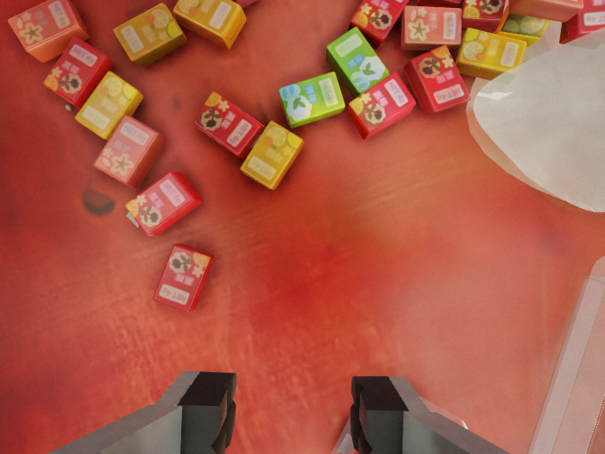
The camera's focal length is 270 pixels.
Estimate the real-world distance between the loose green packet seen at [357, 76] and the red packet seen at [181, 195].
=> 90 millimetres
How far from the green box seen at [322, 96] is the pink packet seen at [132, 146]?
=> 83 millimetres
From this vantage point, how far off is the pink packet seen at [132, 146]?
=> 112 millimetres
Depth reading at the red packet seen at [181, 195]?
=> 112 millimetres
